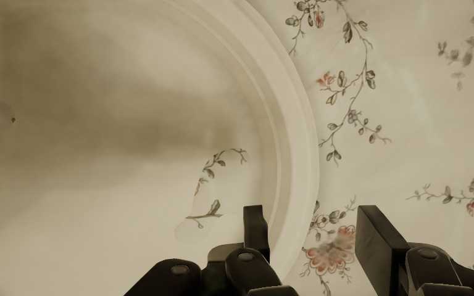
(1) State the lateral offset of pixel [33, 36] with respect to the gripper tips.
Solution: Left: 132 millimetres
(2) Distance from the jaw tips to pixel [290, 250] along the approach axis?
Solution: About 73 millimetres
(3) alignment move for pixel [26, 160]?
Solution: Left: 144 millimetres and up: 6 millimetres
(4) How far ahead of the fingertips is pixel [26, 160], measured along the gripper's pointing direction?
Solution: About 76 millimetres
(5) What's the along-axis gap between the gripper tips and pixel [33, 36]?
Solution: About 77 millimetres
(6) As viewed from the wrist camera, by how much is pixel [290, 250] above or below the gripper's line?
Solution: Down: 50 millimetres
